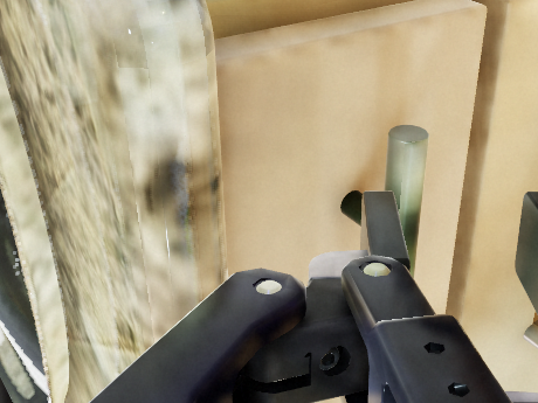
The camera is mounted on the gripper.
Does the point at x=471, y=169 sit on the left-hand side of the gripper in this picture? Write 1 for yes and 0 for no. 0
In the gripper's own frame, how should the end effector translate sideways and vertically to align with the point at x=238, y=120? 54 mm to the left, 15 mm up.
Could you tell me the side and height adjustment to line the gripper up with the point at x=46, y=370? 129 mm to the left, 84 mm down.
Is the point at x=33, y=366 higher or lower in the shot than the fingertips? Lower.
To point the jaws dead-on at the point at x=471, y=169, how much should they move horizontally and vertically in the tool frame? 30 mm to the right, 28 mm down.
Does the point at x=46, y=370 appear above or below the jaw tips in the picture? Below.
